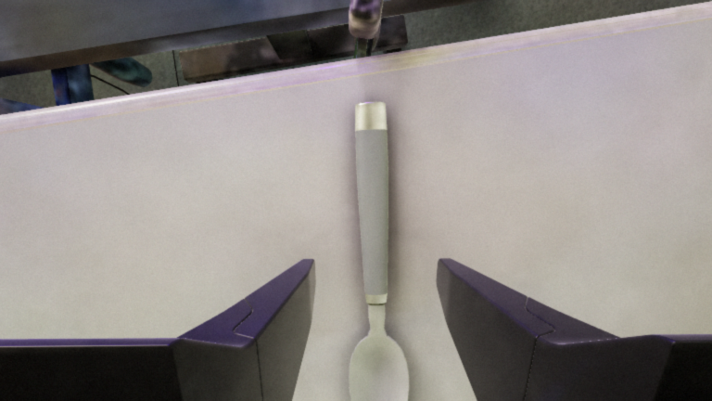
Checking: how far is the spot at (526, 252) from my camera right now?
About 6.4 inches
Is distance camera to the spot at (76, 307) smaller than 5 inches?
No
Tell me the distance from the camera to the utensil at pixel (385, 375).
About 6.4 inches
